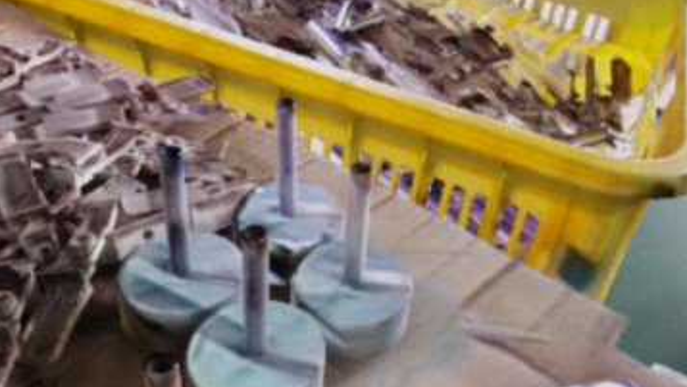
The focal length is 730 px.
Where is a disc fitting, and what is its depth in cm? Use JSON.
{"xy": [324, 287], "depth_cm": 35.6}
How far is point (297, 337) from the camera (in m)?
0.329
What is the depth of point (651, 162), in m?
0.540
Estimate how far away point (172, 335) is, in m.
0.338
